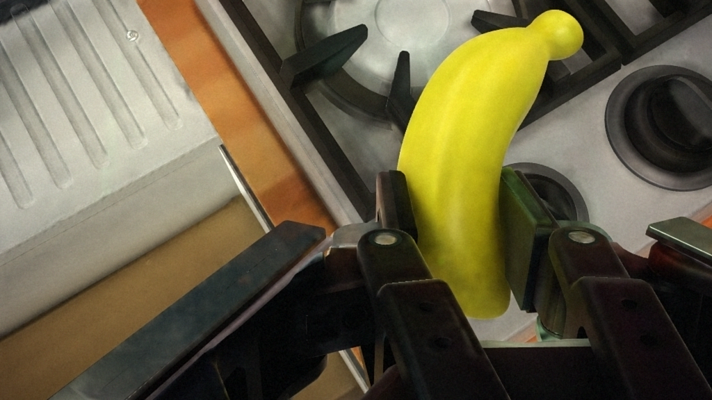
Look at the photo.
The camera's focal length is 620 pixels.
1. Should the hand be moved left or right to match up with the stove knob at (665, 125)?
Right.
